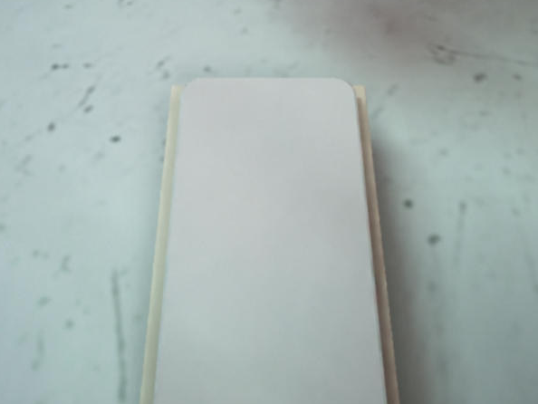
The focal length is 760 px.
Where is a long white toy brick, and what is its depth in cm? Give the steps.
Position in the image: (239, 194)
Opposite edges: (155, 253), (383, 253)
Apparent span = 383 − 155 = 228 px
Physical span ≈ 3.2 cm
Depth = focal length × physical span / apparent span = 760 × 3.2 / 228 = 10.7 cm
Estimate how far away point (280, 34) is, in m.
0.158
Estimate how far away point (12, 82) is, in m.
0.149
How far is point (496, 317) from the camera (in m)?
0.120
